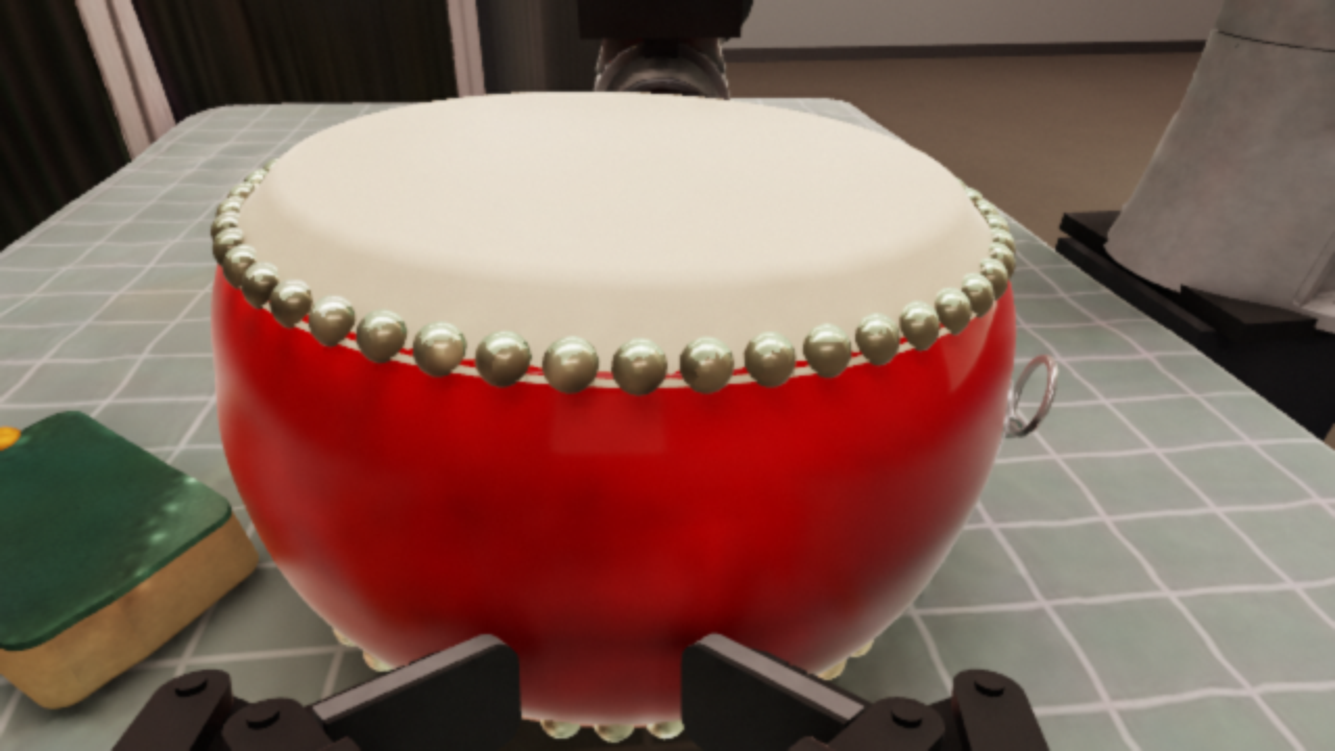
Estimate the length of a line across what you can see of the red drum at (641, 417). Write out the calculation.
Real span ≈ 22.5 cm
Opposite edges: (216, 417), (1045, 417)
Span in the image = 1045 - 216 = 829 px
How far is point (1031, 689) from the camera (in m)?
0.238
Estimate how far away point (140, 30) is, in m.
0.741
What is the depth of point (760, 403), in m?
0.144
